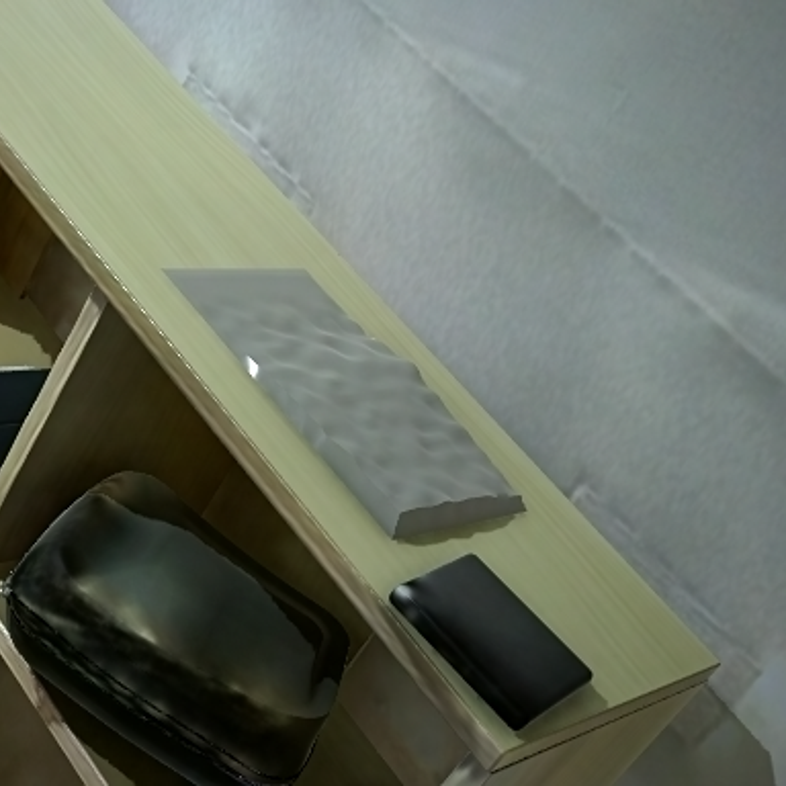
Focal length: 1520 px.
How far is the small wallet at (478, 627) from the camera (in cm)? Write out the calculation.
Real size ≈ 10.3 cm
Opposite edges: (424, 573), (556, 705)
Size in the image = sqrt((556 - 424)^2 + (705 - 573)^2) = 187 px
Distance = focal length * real size / size in the image = 1520 * 10.3 / 187 = 83.7 cm
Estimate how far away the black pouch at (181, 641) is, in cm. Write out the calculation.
Real size ≈ 23.1 cm
Opposite edges: (43, 532), (314, 745)
Size in the image = sqrt((314 - 43)^2 + (745 - 532)^2) = 345 px
Distance = focal length * real size / size in the image = 1520 * 23.1 / 345 = 101.8 cm
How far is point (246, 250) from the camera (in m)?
1.109
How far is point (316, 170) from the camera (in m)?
1.250
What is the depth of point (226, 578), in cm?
106.5
